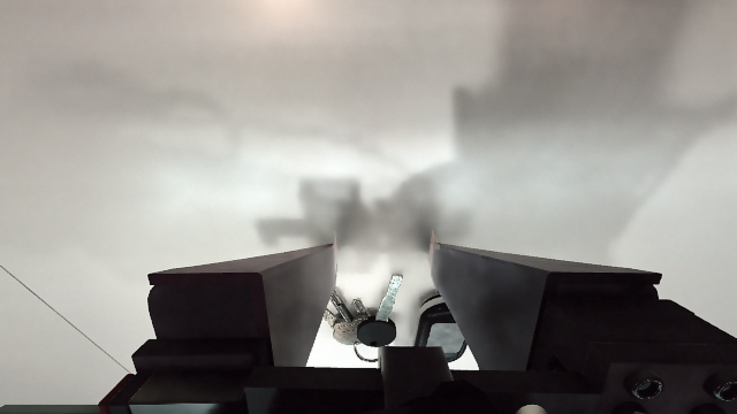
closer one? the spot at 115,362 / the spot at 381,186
the spot at 381,186

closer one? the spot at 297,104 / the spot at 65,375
the spot at 297,104

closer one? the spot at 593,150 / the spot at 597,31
the spot at 597,31

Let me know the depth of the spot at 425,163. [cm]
~10.7 centimeters

